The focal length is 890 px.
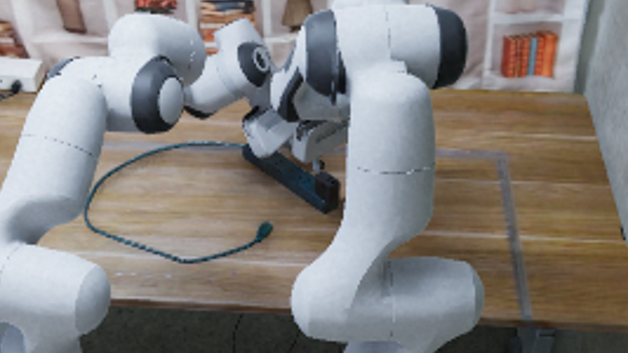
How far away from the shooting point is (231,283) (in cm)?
168.0

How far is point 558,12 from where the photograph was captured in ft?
6.859

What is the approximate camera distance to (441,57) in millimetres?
1121

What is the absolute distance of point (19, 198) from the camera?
117.7 centimetres

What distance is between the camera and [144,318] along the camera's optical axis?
275.6 cm

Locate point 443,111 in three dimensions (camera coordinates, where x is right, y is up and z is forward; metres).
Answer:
(0.304, 0.149, 2.121)

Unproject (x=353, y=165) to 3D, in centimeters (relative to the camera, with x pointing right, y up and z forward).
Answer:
(4.9, 1.2, 109.7)

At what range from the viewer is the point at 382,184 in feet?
3.535

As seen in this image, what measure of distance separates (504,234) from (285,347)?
1.075 meters

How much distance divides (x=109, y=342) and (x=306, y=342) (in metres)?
0.606

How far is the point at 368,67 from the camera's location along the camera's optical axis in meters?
1.106

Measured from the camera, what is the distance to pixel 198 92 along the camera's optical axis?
168.8 centimetres
